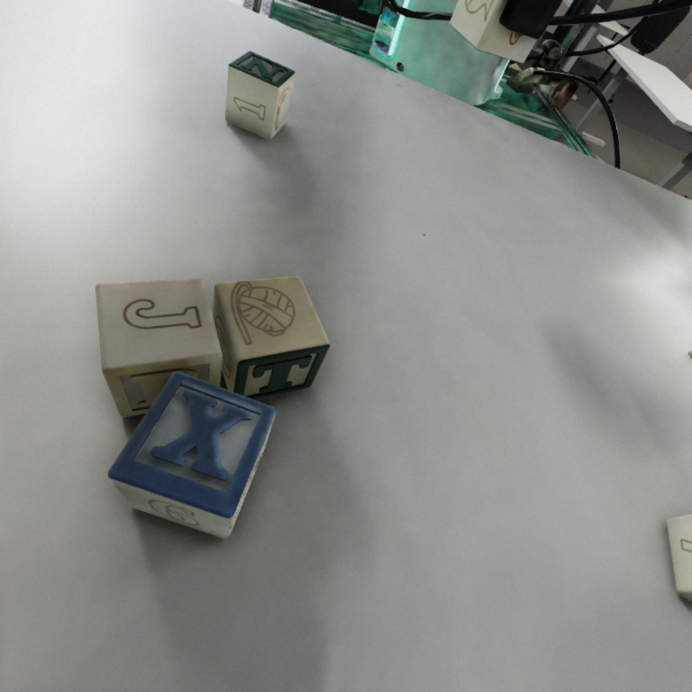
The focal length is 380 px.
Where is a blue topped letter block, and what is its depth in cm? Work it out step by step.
Location: (205, 447)
Opposite edges: (164, 518), (214, 384)
Span in the image = sqrt((214 - 164)**2 + (518 - 384)**2) = 143 px
Physical span ~ 3.7 cm
Distance = focal length * physical span / span in the image = 380 * 3.7 / 143 = 9.8 cm
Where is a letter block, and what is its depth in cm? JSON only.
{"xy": [268, 325], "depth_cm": 12.0}
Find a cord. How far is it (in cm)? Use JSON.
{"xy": [576, 78], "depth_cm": 52.5}
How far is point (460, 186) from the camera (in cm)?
27.7
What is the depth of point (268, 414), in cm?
10.3
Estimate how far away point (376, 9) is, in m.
0.457
